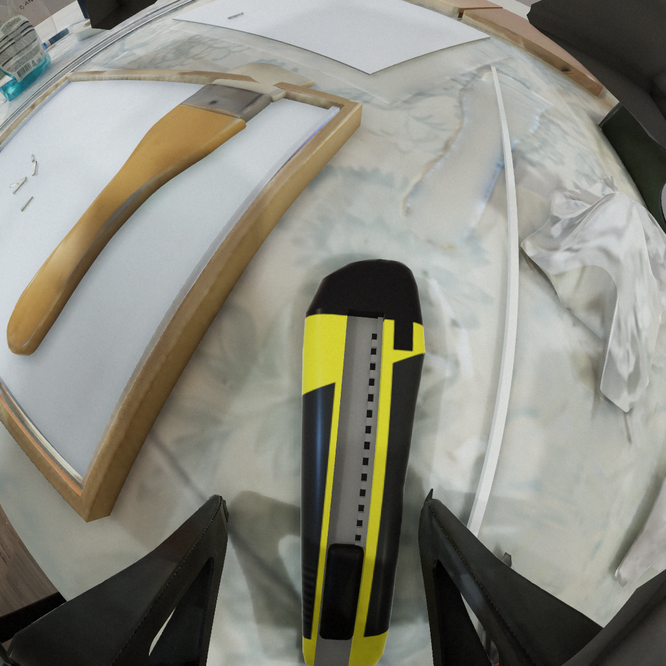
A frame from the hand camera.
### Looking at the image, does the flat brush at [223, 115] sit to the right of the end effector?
no

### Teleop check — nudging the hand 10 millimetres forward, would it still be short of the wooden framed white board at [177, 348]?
yes

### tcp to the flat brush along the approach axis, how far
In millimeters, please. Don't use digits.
ninety-five millimetres

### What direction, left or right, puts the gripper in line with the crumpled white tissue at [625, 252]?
right

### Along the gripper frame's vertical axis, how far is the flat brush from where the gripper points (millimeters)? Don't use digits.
up: one hundred thirty-seven millimetres

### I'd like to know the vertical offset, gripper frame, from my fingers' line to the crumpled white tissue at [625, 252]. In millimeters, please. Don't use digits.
up: eighty-three millimetres

